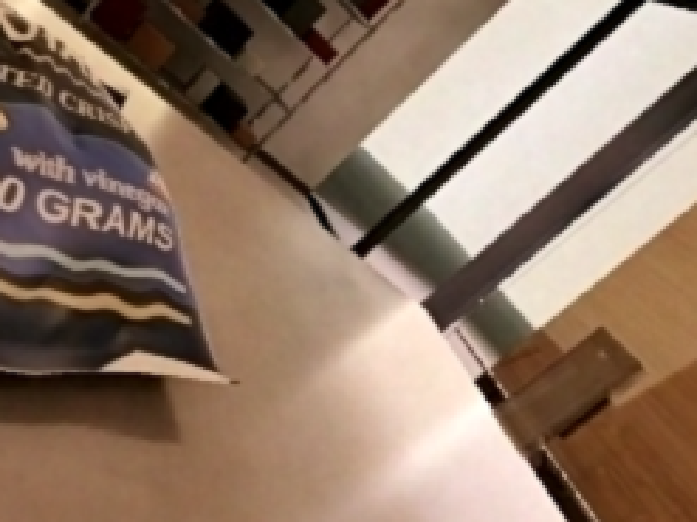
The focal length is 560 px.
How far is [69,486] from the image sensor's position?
0.518 feet

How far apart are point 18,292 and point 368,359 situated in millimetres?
326

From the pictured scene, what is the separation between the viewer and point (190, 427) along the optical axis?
0.718ft

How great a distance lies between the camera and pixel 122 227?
184 mm

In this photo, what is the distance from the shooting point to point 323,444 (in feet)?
0.978

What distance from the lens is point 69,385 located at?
18.0 centimetres

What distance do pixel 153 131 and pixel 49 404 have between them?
0.291m

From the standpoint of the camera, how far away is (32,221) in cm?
15.4

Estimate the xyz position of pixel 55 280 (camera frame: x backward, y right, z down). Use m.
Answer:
(-0.155, -0.088, 0.004)

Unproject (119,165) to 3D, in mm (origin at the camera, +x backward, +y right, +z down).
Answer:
(-200, -91, -39)

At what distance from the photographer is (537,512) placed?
528 mm

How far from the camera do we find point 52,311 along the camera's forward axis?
0.493 ft

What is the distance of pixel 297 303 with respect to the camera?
1.336ft

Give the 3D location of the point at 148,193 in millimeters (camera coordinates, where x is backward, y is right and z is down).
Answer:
(-205, -81, -28)
